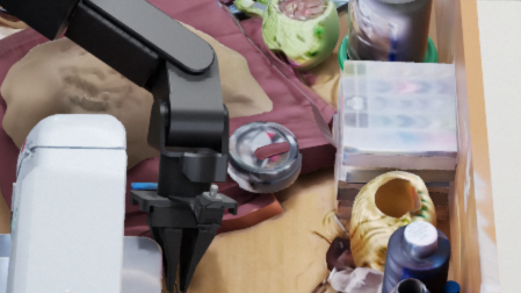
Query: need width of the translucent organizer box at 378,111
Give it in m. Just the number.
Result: 0.12
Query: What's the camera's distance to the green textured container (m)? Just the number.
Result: 2.78
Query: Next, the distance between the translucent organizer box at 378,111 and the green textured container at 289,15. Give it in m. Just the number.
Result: 0.20
